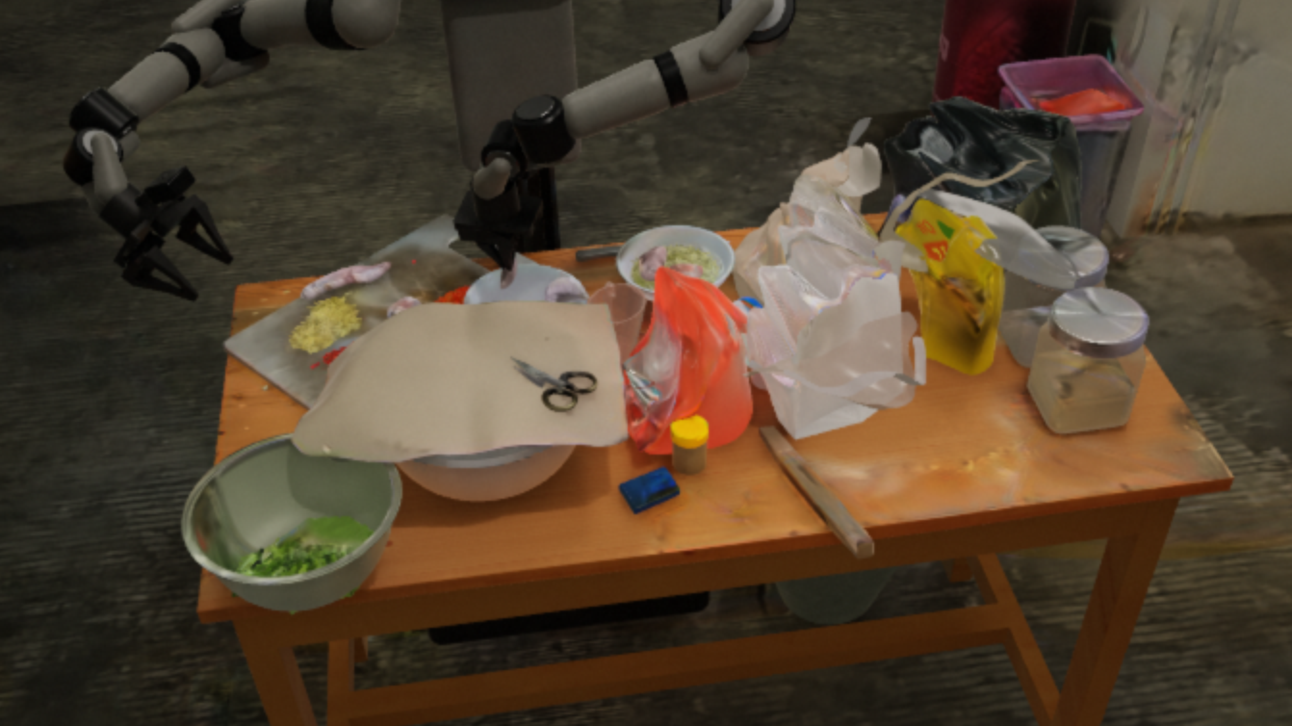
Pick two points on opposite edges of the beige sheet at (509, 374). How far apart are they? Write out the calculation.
True size: about 35.4 cm
Edges: (323, 389), (621, 366)
Size in the image = sqrt((621 - 323)^2 + (389 - 366)^2) = 299 px
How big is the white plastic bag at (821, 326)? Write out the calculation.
True size: about 23.2 cm
Edges: (791, 246), (858, 423)
Size in the image = sqrt((858 - 791)^2 + (423 - 246)^2) = 189 px
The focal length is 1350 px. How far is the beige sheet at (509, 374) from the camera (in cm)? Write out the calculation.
Depth = focal length * true size / size in the image = 1350 * 35.4 / 299 = 159.8 cm
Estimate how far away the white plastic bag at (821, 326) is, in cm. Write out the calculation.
Depth = focal length * true size / size in the image = 1350 * 23.2 / 189 = 165.7 cm
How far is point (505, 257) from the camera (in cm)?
174.0
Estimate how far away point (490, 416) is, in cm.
153.8
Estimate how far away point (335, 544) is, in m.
1.50
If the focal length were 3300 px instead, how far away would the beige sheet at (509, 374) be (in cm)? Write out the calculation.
Depth = focal length * true size / size in the image = 3300 * 35.4 / 299 = 390.7 cm
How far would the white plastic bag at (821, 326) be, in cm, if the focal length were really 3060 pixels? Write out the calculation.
Depth = focal length * true size / size in the image = 3060 * 23.2 / 189 = 375.6 cm
